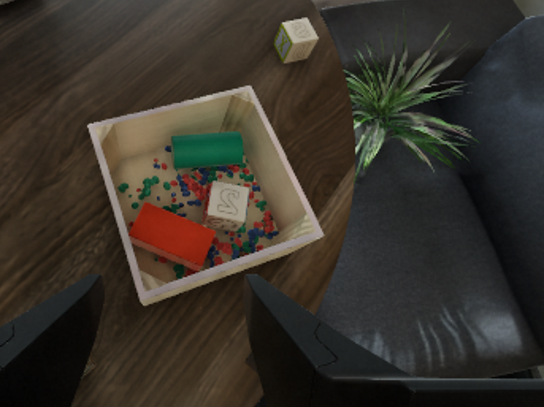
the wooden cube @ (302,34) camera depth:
35.6 cm.
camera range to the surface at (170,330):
25.1 cm.
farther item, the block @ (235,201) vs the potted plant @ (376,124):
The potted plant.
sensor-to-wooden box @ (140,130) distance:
25.1 cm.
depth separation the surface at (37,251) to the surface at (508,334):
91.5 cm.
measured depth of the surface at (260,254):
23.2 cm.
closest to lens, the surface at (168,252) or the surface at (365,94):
The surface at (168,252).
